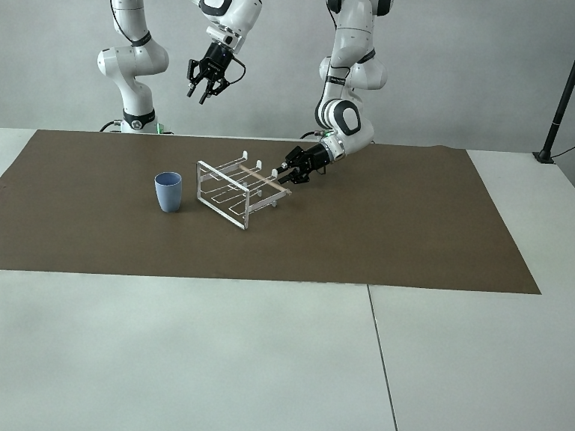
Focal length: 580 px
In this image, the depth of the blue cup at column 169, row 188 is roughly 1.7 m.
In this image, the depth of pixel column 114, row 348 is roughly 1.3 m.
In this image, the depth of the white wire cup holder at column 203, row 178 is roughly 1.8 m.
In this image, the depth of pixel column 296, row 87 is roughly 2.7 m.
